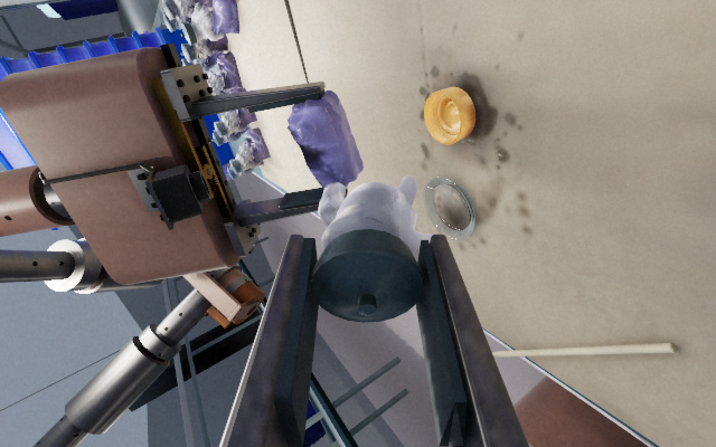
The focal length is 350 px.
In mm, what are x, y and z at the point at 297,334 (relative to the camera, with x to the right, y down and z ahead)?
(-12, 22, 69)

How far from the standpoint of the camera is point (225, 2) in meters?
0.461

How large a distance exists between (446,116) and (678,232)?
131 millimetres

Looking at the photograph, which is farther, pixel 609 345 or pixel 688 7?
pixel 609 345

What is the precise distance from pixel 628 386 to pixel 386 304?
0.639 ft

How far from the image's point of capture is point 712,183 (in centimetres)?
12.8

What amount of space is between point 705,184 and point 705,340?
7.3cm

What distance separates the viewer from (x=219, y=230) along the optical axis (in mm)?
234

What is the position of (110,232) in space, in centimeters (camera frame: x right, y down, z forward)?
(-15.9, 0.6, 22.4)

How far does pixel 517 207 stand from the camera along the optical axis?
21.0 centimetres

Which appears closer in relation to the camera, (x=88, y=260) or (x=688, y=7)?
(x=688, y=7)

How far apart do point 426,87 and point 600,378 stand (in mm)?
211

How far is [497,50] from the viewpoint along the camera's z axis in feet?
0.583

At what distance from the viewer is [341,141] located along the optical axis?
0.206 metres

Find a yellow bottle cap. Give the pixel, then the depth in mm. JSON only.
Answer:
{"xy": [452, 115], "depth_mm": 219}

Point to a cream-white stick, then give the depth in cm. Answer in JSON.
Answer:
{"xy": [610, 349], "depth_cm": 19.1}

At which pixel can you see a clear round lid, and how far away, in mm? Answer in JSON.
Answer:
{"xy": [449, 196], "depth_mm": 255}

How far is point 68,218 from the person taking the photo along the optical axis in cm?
24.2

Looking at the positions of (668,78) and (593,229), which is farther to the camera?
(593,229)

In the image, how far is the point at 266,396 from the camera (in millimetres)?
59
